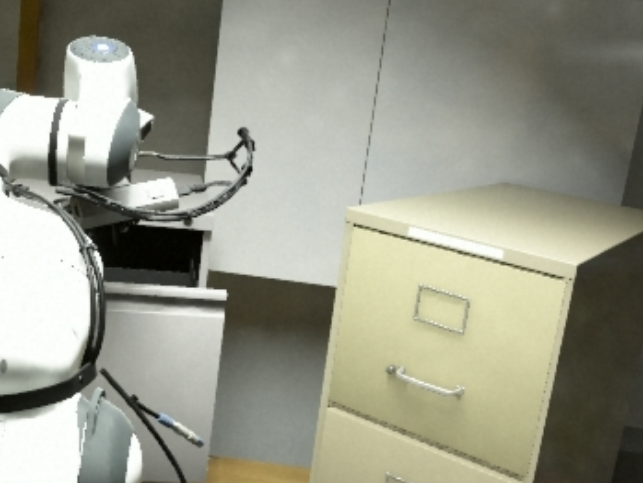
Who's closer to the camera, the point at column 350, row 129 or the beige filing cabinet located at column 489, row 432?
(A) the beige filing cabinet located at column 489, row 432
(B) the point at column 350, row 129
A
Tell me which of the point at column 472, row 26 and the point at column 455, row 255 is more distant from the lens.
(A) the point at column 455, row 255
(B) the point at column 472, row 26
B
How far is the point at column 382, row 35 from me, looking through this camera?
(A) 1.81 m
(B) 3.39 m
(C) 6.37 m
A
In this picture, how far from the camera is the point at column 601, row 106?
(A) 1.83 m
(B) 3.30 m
A
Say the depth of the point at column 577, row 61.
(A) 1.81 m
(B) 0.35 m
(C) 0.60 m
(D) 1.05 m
A
